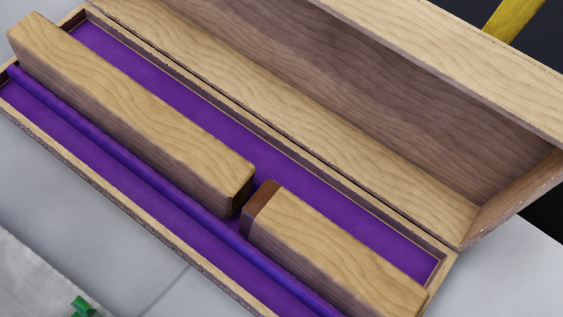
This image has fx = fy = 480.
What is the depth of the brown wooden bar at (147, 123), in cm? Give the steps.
Actual size ≈ 14.9 cm
Edges: (15, 24), (246, 198)
Size in pixels = √((246 - 15)² + (198 - 24)²) = 289 px
Depth = focal length × actual size / size in pixels = 480 × 14.9 / 289 = 24.7 cm
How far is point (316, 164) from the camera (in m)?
0.25
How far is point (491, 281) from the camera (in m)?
0.24
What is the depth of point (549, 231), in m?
0.26
